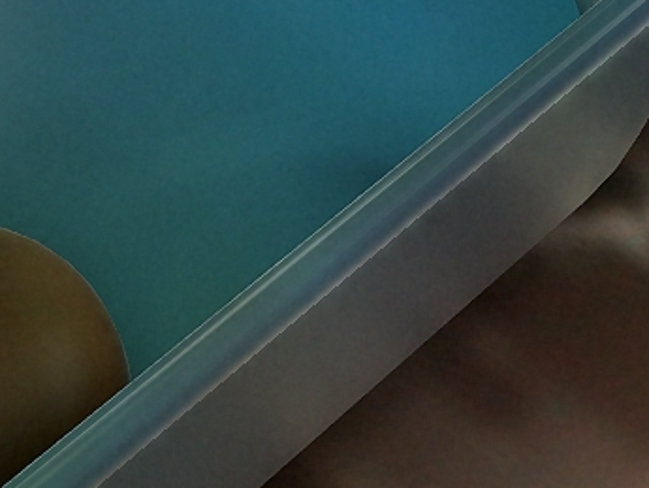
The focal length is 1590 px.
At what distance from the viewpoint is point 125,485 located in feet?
0.422

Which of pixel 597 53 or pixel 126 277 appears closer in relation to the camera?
pixel 597 53

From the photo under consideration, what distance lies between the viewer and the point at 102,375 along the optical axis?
0.158 meters

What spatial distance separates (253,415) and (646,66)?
5.5cm

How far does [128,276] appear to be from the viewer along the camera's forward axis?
190mm

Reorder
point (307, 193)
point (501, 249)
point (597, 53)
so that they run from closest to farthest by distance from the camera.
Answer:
point (597, 53), point (501, 249), point (307, 193)

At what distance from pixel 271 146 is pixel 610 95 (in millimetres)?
53

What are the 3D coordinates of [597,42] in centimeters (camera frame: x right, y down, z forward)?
(2.4, -1.7, 14.2)

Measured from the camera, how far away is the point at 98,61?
0.210 meters

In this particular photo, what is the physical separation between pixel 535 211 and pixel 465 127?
4.3 centimetres

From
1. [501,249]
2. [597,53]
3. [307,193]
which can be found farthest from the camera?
[307,193]

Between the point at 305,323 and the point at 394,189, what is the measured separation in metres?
0.014

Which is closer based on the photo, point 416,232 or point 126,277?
point 416,232

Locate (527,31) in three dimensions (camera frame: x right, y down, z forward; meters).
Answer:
(0.027, -0.028, 0.214)

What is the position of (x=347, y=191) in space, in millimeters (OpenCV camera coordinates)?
(3, -7, 198)

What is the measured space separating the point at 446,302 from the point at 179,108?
0.165ft

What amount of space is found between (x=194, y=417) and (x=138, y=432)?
13 mm

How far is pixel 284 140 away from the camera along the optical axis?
20.3 centimetres

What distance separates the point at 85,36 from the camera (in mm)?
213

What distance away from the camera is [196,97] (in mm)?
207

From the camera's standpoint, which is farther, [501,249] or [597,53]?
[501,249]

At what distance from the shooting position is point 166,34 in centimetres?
21.3

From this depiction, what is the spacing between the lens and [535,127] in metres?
0.148
